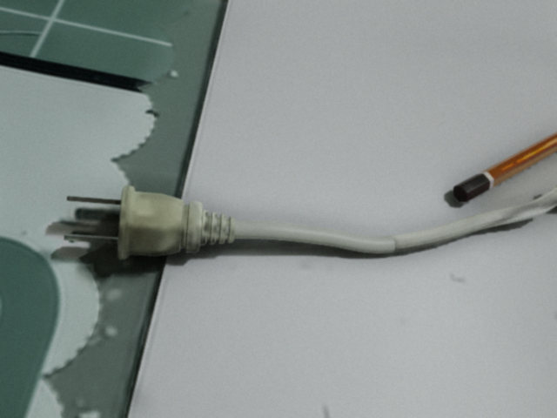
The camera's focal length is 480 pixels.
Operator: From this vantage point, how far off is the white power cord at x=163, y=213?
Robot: around 14.5 cm
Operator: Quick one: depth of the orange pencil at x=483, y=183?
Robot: around 18.4 cm
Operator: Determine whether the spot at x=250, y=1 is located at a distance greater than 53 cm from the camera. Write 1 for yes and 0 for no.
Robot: 0
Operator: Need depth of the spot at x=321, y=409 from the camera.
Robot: around 14.0 cm
